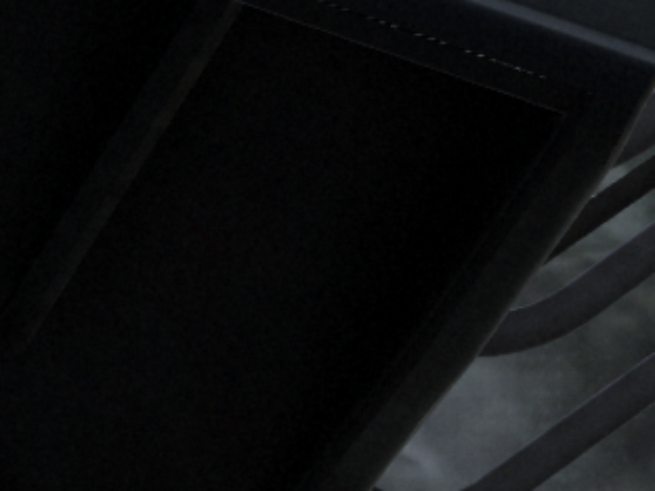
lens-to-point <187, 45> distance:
395 mm
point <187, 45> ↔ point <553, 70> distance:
20 mm
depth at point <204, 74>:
416 mm
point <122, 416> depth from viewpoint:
435 mm
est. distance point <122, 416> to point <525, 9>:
58 mm
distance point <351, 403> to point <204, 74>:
22 mm
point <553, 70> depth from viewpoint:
388 mm
